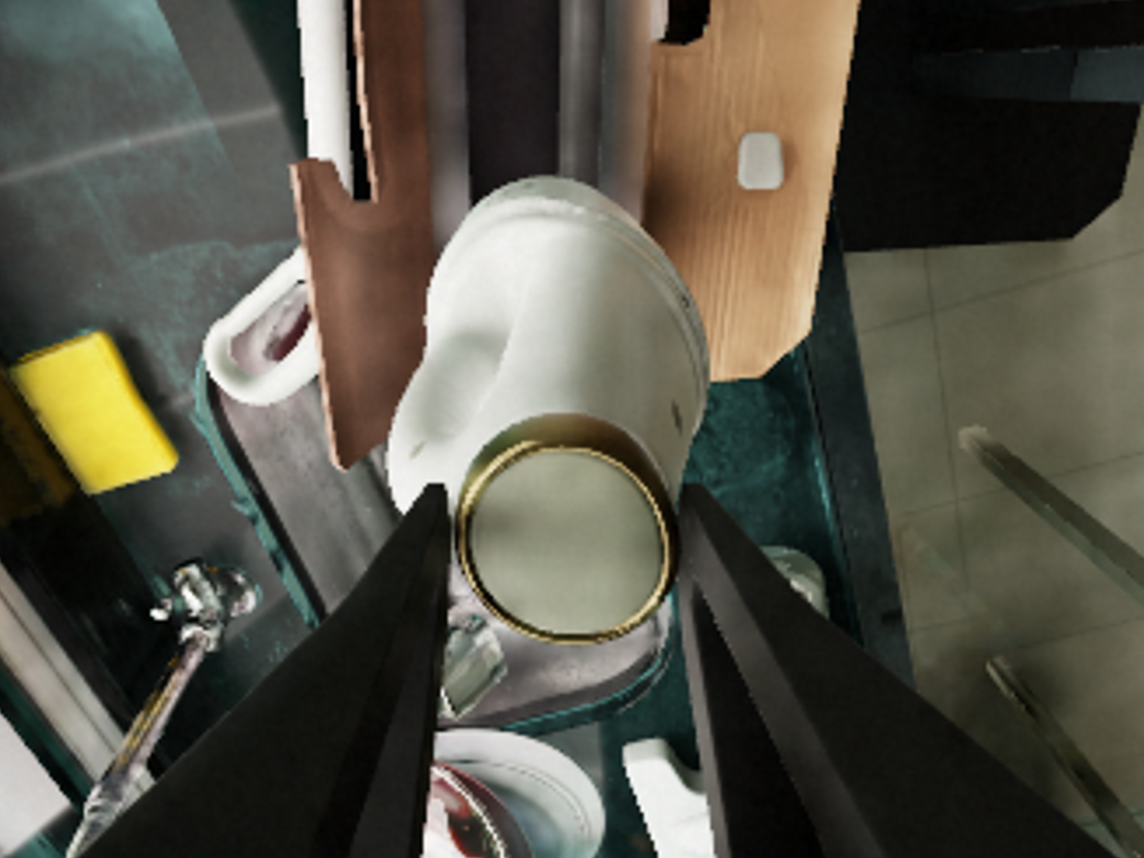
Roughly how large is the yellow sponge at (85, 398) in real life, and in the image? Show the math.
Physical size ≈ 11.0 cm
Edges: (56, 347), (132, 480)
Size in the image = √((132 − 56)² + (480 − 347)²) = 153 px
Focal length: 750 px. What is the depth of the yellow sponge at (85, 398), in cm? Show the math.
Depth = focal length × physical size / size in the image = 750 × 11.0 / 153 = 53.9 cm
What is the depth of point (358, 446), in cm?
27.3
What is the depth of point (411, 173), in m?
0.287
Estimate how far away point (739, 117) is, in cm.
29.6
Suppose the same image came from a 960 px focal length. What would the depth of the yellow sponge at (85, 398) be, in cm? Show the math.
Depth = focal length × physical size / size in the image = 960 × 11.0 / 153 = 69.0 cm
